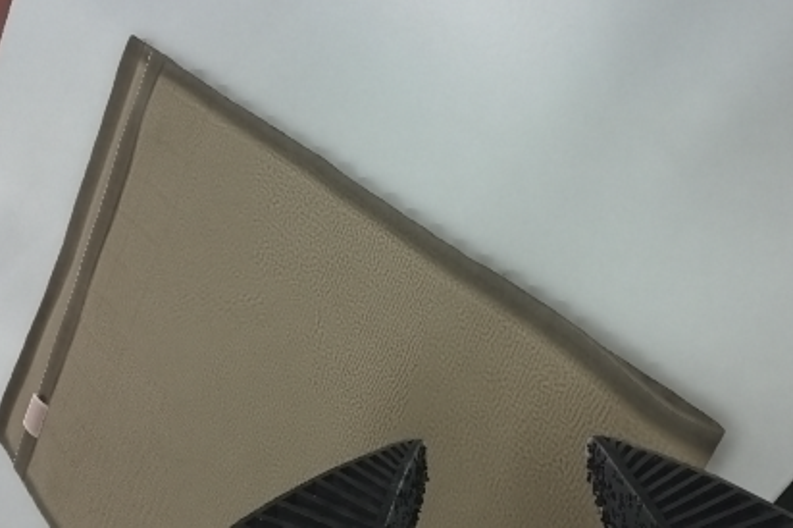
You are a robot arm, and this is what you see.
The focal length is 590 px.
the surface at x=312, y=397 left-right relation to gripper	Left.
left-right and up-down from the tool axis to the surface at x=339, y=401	Left by 7 cm / down by 6 cm.
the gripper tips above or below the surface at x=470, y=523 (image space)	Above.
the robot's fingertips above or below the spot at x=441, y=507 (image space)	Above.
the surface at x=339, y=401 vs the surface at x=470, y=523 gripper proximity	The surface at x=470, y=523.
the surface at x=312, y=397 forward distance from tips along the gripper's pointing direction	14 cm.
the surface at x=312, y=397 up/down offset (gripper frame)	Down by 6 cm.
